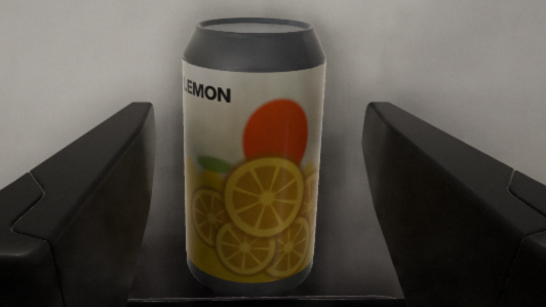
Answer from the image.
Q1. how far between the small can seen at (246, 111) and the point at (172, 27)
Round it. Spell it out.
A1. three centimetres

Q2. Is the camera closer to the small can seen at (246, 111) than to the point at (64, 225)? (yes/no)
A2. no

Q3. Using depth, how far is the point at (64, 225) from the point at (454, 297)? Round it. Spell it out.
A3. five centimetres

